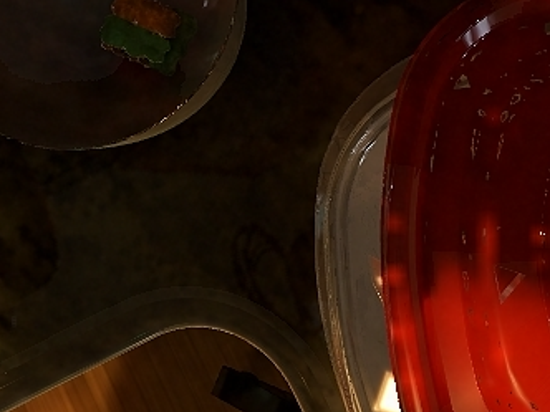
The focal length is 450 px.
Operator: distance the point at (27, 217) and the orange gummy sweet at (168, 20)
Answer in a sentence.
Robot: A straight line from the point at (27, 217) to the orange gummy sweet at (168, 20) would be 4.8 in long.
Operator: Need depth of the point at (234, 234) from the camera. Answer in a sentence.
Robot: The point at (234, 234) has a depth from the camera of 9.0 in.
Operator: What's the distance from my viewpoint to the orange gummy sweet at (168, 20)? Answer in a sentence.
Robot: Relative to the camera, the orange gummy sweet at (168, 20) sits at a depth of 8.3 in.
Operator: distance from camera to the point at (27, 217)? Answer in a sentence.
Robot: As far as I can tell, the point at (27, 217) is 10.1 in from the camera.
Operator: depth of the point at (302, 292)
Answer in a sentence.
Robot: From the viewpoint of this photo, the point at (302, 292) is 8.7 in away.
Operator: how far away is the point at (101, 106) from the camera in this shot
Answer in a sentence.
Robot: The distance between the camera and the point at (101, 106) comes out to 8.9 in.
Operator: Depth estimate for the point at (186, 50), please. Answer in a sentence.
Robot: The distance between the lens and the point at (186, 50) is 8.8 in.
